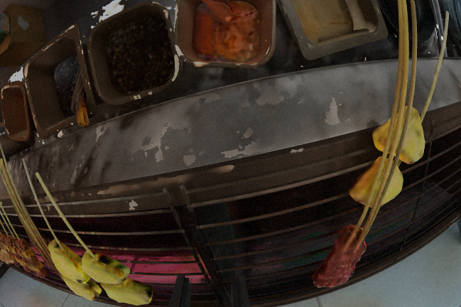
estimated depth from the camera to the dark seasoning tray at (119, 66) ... 274 mm.
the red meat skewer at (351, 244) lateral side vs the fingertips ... Right.
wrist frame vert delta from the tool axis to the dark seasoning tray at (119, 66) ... Up 159 mm.
